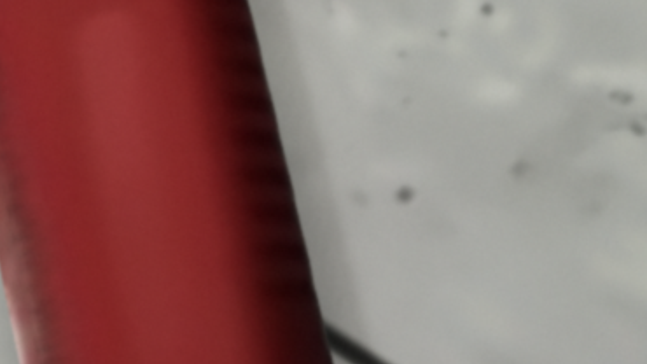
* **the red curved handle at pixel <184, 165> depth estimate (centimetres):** 38
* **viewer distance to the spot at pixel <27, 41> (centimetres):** 38
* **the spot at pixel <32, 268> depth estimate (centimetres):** 38
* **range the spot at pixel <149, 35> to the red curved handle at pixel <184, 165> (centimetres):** 2
